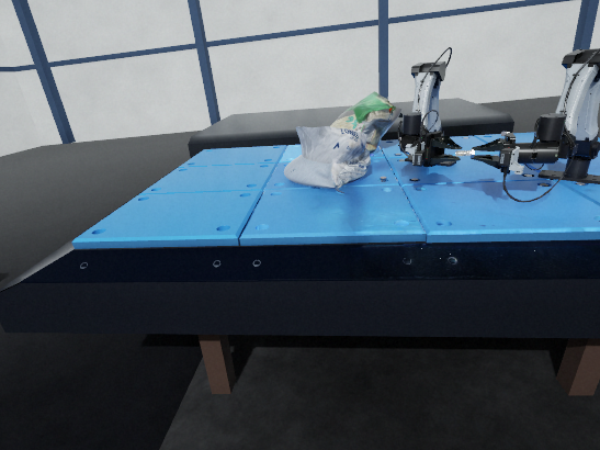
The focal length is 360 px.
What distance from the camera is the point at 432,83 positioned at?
1.249 m

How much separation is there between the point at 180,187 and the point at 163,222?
37.1cm

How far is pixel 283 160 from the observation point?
175.3 centimetres

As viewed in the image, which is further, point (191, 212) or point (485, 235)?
point (191, 212)

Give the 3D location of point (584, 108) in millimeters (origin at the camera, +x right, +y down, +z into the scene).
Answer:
(835, -343, 1098)

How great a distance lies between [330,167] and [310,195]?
13.2 centimetres

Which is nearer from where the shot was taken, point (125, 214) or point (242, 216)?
point (242, 216)

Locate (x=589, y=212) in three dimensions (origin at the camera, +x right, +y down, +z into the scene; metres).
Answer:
(0.777, -0.033, 0.991)

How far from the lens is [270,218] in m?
1.098

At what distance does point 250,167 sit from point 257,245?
754mm

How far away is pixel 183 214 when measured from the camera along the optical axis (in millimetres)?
1182

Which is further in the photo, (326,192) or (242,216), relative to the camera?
(326,192)

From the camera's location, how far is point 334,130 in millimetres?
1266

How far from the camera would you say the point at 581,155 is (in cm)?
118.0

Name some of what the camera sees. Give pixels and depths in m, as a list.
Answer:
- blue panel (482,202): 1.106 m
- white sack (344,156): 1.296 m

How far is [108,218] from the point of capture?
1192mm

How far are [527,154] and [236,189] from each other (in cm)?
94.2

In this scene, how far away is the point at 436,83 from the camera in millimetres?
1304
